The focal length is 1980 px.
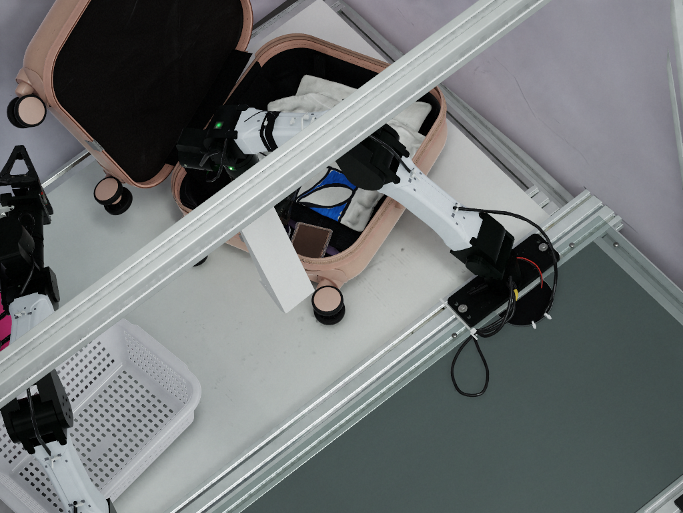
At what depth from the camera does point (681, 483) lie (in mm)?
3101

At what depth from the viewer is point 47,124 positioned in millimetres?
3664

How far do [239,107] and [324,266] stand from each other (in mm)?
330

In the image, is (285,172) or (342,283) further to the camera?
(342,283)

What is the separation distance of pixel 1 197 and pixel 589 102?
0.957 meters

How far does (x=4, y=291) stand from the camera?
316.6 centimetres

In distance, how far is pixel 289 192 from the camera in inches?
94.02

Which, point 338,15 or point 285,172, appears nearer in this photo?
point 285,172

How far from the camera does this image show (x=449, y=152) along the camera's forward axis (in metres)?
3.560

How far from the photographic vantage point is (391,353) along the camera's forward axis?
3340 mm

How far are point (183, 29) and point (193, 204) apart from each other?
31.2 centimetres

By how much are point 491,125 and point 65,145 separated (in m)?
0.803

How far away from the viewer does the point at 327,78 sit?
366.1 cm

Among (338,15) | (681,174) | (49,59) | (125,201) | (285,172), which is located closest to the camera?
(285,172)

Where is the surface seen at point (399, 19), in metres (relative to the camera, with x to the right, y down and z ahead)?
(0.106, -0.435, 3.643)

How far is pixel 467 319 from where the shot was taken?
3332 mm

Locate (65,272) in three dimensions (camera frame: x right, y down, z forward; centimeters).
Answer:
(-50.4, 3.0, 360.5)
